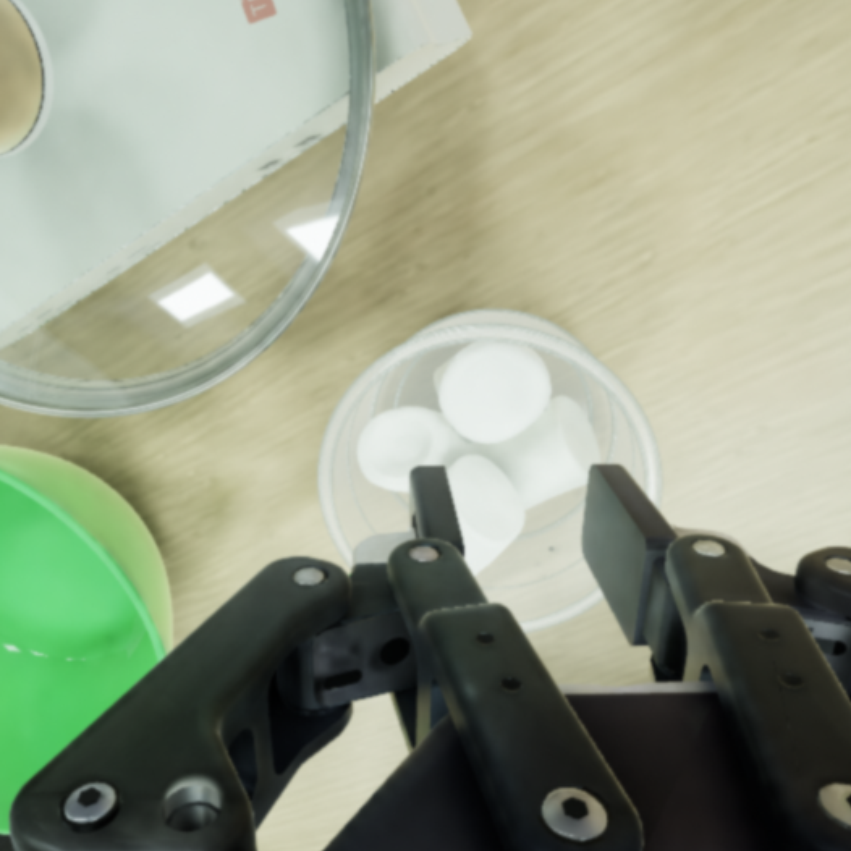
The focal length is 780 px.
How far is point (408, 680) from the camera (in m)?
0.12
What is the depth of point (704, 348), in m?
0.25
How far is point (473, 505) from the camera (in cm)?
22.4
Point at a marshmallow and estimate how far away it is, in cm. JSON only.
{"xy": [500, 372], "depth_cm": 19.9}
